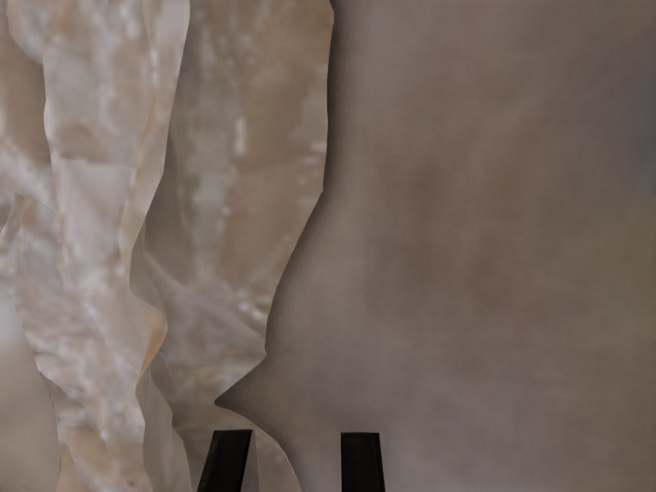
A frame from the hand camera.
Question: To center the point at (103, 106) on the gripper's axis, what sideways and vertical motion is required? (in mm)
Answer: 35 mm to the left / 65 mm up

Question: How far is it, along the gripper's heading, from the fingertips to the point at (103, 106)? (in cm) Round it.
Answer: 2 cm

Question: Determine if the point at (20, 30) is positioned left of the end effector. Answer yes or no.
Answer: yes

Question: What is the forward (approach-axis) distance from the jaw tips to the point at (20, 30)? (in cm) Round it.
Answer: 4 cm

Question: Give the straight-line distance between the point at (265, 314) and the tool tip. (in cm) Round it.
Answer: 3 cm

